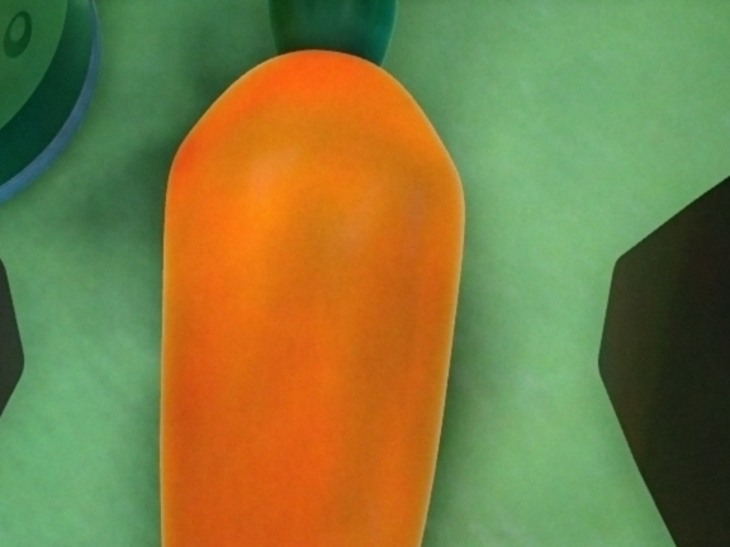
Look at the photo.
Work out whether the spot at (246, 476) or the spot at (115, 399) is the more distant one. Tell me briefly. Answer: The spot at (115, 399), it's more distant.
how much deeper in the frame is the spot at (586, 237) than the spot at (281, 418)
Answer in centimetres. A rough figure will do. Tell me briefly. Answer: That's about 3 cm.
Checking: how far is the spot at (394, 279) from my camera right now in centimetres? A rough figure will do. Tell me briefly. Answer: That's 8 cm.
From the camera, how far is the spot at (164, 328) in centimetres? A rough figure will do. Tell me briefly. Answer: The spot at (164, 328) sits about 8 cm away.
Find the distance between the spot at (12, 275) and the camera. Answer in centimetres. A rough figure will do. Tell me briefly. Answer: Its depth is about 11 cm.
distance from the spot at (164, 328) to the spot at (12, 275) in centimetres? A rough figure will do. Tell me briefly. Answer: 3 cm or so.
